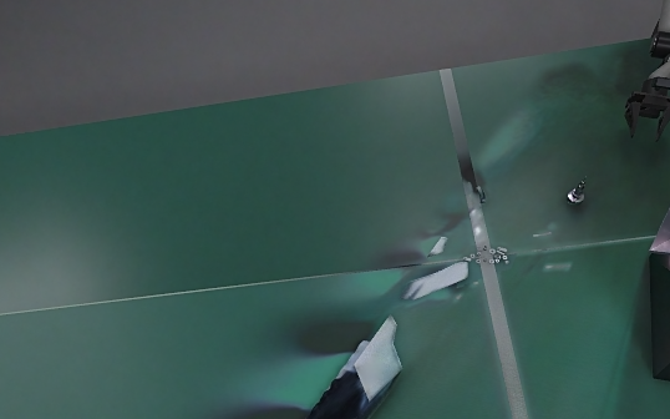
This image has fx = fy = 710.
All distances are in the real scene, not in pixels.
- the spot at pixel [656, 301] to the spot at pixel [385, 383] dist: 61 centimetres
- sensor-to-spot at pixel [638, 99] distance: 184 centimetres
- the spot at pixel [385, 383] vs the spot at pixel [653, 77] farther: the spot at pixel [653, 77]
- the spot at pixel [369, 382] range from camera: 156 centimetres
